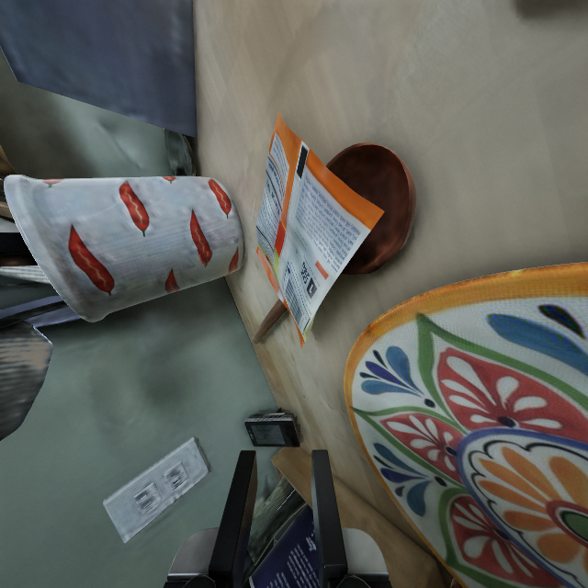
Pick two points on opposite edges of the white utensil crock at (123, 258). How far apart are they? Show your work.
Actual size ≈ 13.2 cm
Opposite edges: (123, 308), (124, 177)
Size in the image = √((124 - 123)² + (308 - 177)²) = 131 px
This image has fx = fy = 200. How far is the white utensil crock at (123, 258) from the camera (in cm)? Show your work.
Depth = focal length · actual size / size in the image = 200 · 13.2 / 131 = 20.2 cm
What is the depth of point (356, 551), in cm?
6.3
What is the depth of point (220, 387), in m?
0.358
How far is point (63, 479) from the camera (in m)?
0.250
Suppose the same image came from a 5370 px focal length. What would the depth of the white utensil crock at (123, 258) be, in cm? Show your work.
Depth = focal length · actual size / size in the image = 5370 · 13.2 / 131 = 541.1 cm
